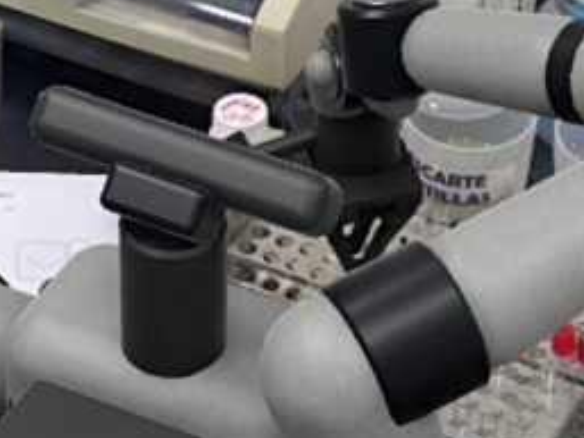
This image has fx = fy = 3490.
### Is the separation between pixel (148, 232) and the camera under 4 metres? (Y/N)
Y

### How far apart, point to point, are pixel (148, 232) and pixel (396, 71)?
Straight line: 0.28 metres.

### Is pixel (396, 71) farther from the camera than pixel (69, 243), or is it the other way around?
Pixel (69, 243) sits farther back.

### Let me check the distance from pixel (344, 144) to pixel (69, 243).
Somewhere around 0.30 metres.

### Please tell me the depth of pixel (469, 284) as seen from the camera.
Roughly 1.86 metres.

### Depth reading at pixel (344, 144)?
Close to 2.27 metres.

